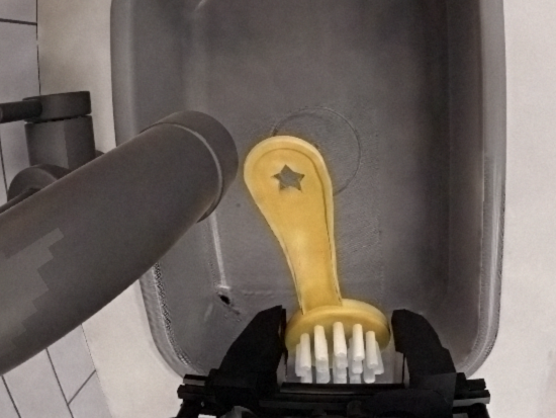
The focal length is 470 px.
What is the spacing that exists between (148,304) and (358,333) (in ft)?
0.404

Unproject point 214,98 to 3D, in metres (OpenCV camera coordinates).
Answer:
(-0.039, -0.065, 0.278)

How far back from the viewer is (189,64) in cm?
27.0

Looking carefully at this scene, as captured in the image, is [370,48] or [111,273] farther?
[370,48]

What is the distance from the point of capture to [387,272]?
291 mm

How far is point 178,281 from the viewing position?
0.259 meters

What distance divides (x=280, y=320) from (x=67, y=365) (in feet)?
0.489

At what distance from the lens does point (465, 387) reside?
133mm

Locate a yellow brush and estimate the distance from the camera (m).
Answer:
[359, 336], 0.162 m

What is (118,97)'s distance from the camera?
0.694ft

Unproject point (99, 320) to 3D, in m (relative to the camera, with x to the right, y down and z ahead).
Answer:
(-0.103, 0.065, 0.256)

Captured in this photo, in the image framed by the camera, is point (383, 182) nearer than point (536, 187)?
No

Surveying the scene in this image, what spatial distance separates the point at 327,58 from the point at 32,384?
0.238 metres

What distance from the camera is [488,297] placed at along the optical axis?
0.689 ft

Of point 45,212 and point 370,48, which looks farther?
point 370,48

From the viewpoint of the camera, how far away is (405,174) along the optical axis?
27.2 centimetres

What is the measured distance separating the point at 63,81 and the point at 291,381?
0.637 ft

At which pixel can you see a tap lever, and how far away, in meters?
(19, 112), 0.164 meters

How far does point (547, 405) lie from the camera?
0.230 metres
